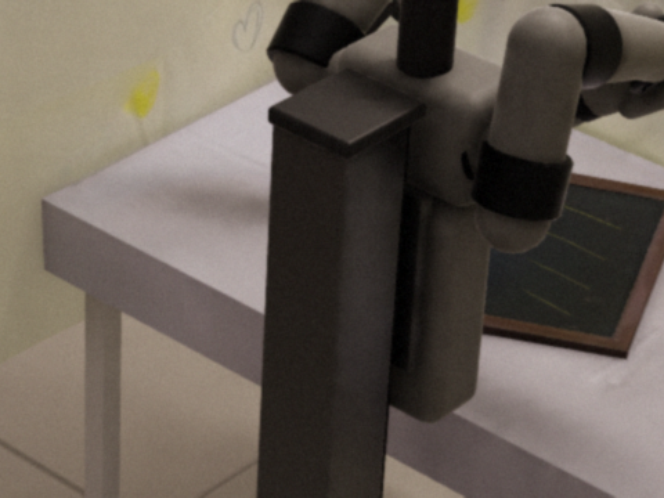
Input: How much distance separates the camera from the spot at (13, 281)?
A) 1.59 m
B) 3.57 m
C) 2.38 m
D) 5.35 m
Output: B
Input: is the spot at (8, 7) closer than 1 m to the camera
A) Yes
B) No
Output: B
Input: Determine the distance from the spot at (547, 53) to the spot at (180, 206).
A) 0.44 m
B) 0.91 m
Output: B
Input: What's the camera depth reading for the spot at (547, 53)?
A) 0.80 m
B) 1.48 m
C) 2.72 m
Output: C
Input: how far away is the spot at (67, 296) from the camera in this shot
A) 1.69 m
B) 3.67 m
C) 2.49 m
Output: B
